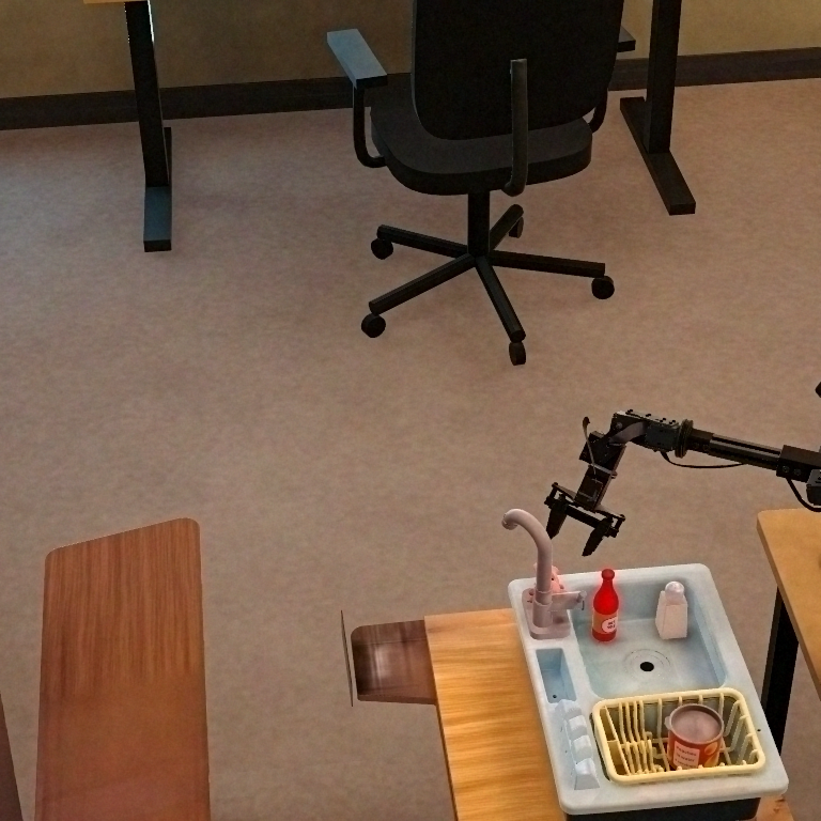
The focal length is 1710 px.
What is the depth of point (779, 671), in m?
2.672
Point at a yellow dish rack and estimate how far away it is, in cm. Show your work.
Pixel: (619, 771)
Endpoints: (597, 743), (754, 728)
Apparent size = sqrt((754 - 597)**2 + (743 - 728)**2) = 158 px
Actual size ~ 18.9 cm
Distance = focal length * actual size / apparent size = 1710 * 18.9 / 158 = 204.6 cm
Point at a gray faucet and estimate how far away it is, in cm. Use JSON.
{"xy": [544, 615], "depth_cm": 216.4}
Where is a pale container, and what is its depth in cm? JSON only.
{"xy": [676, 605], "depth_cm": 221.8}
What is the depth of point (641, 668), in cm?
224.3
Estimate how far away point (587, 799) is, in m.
1.964
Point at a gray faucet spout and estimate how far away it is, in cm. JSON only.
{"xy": [509, 517], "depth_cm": 214.1}
